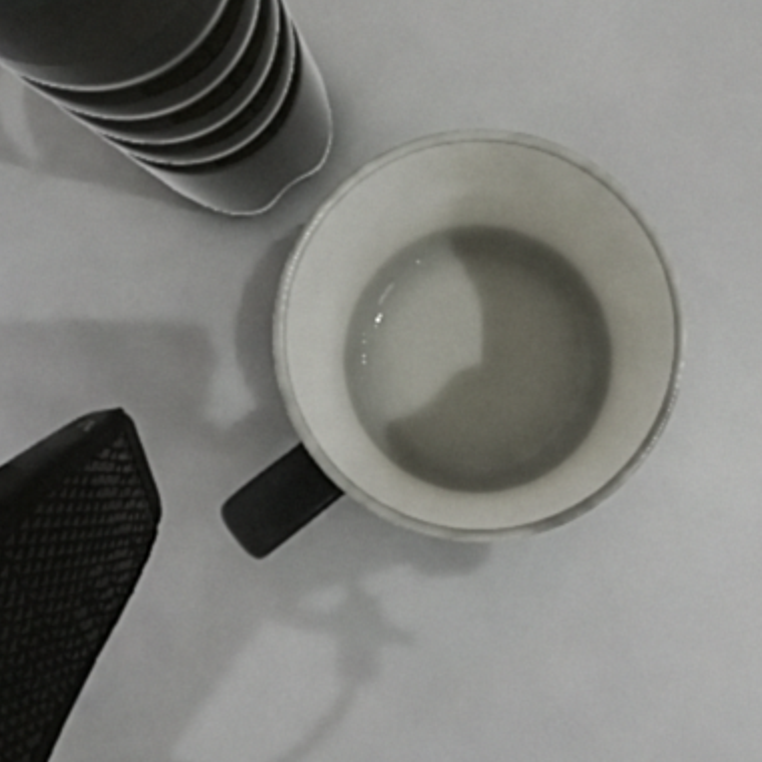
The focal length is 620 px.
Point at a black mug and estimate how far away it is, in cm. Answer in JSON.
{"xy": [504, 343], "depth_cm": 20.9}
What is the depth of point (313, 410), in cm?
13.9
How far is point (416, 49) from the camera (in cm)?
21.7
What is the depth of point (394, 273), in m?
0.21
